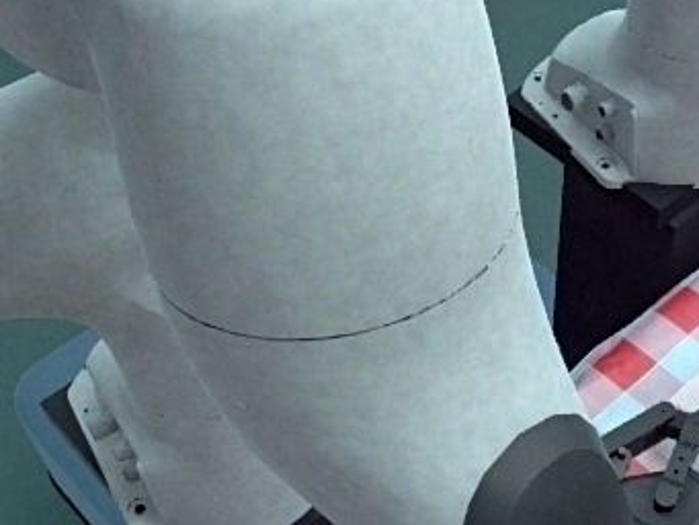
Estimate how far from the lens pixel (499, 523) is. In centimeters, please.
32.0

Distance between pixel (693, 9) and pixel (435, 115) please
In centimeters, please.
67.5

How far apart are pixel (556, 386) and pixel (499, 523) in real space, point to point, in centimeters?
4.6

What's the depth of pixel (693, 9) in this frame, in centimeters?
88.2

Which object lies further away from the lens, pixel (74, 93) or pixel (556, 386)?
pixel (74, 93)

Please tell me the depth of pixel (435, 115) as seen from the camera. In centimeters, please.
27.8

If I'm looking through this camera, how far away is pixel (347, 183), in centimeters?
27.6

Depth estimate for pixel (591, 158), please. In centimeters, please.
104.3

